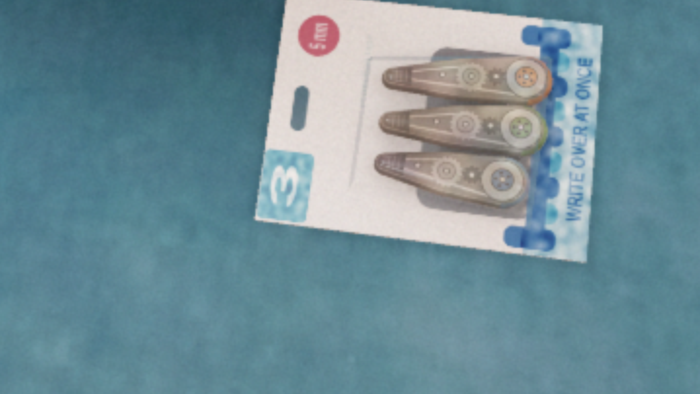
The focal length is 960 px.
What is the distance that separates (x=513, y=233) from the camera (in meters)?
0.475

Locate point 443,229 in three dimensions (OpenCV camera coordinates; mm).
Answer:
(47, 16, 478)

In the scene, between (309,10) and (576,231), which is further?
(309,10)

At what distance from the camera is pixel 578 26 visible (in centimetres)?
49.7

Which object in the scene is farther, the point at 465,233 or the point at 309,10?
the point at 309,10

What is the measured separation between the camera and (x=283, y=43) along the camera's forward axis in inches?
19.95

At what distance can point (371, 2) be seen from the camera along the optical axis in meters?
0.508

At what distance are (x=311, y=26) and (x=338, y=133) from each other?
0.062m

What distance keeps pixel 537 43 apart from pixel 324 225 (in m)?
0.146

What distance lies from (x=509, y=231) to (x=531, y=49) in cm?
9.7

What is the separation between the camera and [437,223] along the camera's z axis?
18.87 inches

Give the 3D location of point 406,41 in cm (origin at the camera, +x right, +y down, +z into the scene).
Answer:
(3.0, -8.2, 50.2)

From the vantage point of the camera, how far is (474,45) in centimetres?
49.9

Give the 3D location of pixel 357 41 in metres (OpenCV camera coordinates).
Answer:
(0.004, -0.082, 0.504)

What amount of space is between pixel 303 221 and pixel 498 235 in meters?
0.098

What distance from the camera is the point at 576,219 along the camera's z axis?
1.556 ft

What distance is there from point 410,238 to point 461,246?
0.084 feet

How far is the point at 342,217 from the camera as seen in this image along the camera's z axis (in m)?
0.484

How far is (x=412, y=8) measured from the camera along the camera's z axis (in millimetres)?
506

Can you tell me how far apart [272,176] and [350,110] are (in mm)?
53
